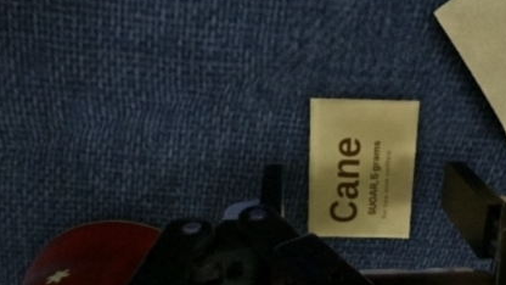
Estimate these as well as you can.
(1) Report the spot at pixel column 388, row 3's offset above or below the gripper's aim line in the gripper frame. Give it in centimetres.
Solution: up by 7.2 cm
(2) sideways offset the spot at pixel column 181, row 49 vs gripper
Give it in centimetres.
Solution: left by 7.3 cm
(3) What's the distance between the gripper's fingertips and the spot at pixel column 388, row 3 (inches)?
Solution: 2.9 in
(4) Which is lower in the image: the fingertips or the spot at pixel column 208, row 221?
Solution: the spot at pixel column 208, row 221
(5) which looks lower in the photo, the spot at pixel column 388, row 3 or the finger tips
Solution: the finger tips
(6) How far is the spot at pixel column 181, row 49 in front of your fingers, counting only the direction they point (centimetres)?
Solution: 0.7 cm
